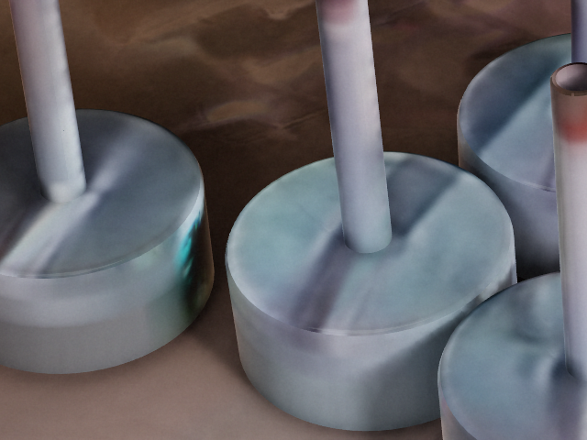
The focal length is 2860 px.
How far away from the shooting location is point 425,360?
0.576 m

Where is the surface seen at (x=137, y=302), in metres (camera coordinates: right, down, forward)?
(-0.033, 0.017, 0.599)

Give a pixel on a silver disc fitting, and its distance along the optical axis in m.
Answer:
(88, 238), 0.598 m

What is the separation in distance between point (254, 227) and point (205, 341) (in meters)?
0.030

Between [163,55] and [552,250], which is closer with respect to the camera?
[552,250]

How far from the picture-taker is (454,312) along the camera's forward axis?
0.573 meters

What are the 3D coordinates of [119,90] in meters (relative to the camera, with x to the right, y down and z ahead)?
(-0.041, -0.031, 0.683)

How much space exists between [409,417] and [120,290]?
66mm

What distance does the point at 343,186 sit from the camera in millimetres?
579

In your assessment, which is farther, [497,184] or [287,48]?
[287,48]

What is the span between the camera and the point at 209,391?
0.601m

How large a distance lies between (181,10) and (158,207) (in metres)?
0.112

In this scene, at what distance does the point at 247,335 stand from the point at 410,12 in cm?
13.6

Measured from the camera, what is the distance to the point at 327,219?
59.7 centimetres

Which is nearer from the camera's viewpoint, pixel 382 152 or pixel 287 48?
pixel 382 152

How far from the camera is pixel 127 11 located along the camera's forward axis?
70.7 centimetres

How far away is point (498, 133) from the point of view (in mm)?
615

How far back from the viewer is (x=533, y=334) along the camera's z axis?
1.850 feet
